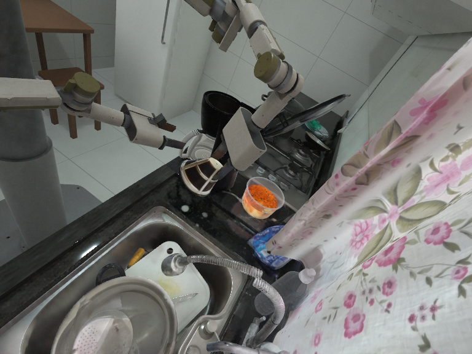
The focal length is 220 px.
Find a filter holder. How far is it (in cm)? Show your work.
Position in the image: (203, 174)
Edge pixels: (181, 161), (215, 183)
Size in pixels = sqrt((215 - 181)**2 + (183 - 161)**2) = 40 px
Physical size ~ 11.7 cm
Distance from the camera = focal length * physical size / size in pixels = 220 * 11.7 / 40 = 64.3 cm
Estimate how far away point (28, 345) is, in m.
0.490
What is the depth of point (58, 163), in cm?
173.5
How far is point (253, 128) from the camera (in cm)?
53.8
